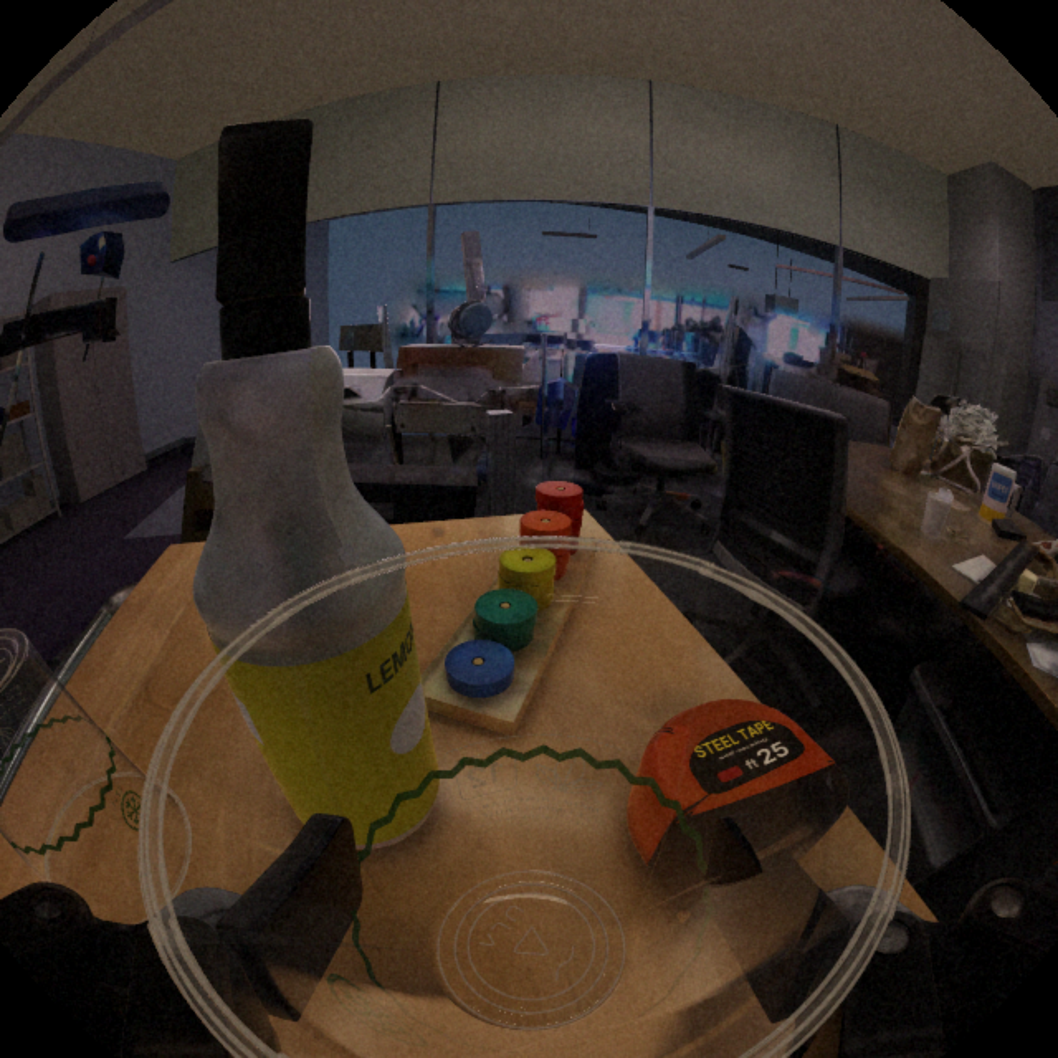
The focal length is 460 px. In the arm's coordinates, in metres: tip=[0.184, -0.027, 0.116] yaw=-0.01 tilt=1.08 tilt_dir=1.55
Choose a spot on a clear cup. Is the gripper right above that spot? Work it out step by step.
Clear cup: pixel (493, 759)
Going straight down, the gripper lands at: (525, 920)
Error right in the picture ~ -0.008 m
Error up in the picture ~ 0.025 m
Picture right, in the arm's axes = (cos(yaw), sin(yaw)) = (cos(-0.01), sin(-0.01)) = (1.000, -0.010)
Picture up, in the arm's axes = (-sin(yaw), cos(yaw)) = (0.010, 1.000)
Move = error right * picture right + error up * picture up = -0.008 * (1.000, -0.010) + 0.025 * (0.010, 1.000) = (-0.008, 0.025) m
Target = tip + move = (0.184, -0.027) + (-0.008, 0.025) = (0.176, -0.002) m
Length of the move = sqrt((-0.008)**2 + 0.025**2) = 0.026 m
Lined up (within 0.02 m)? 0.026 >= 0.02, so no
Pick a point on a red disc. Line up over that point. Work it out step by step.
Red disc: pixel (551, 498)
Going straight down, the gripper lands at: (525, 920)
Error right in the picture ~ 0.017 m
Error up in the picture ~ 0.282 m
Picture right, in the arm's axes = (cos(yaw), sin(yaw)) = (cos(-0.01), sin(-0.01)) = (1.000, -0.010)
Picture up, in the arm's axes = (-sin(yaw), cos(yaw)) = (0.010, 1.000)
Move = error right * picture right + error up * picture up = 0.017 * (1.000, -0.010) + 0.282 * (0.010, 1.000) = (0.020, 0.282) m
Target = tip + move = (0.184, -0.027) + (0.020, 0.282) = (0.204, 0.255) m
Length of the move = sqrt(0.020**2 + 0.282**2) = 0.283 m
Lined up before moving (within 0.02 m)? 0.283 >= 0.02, so no
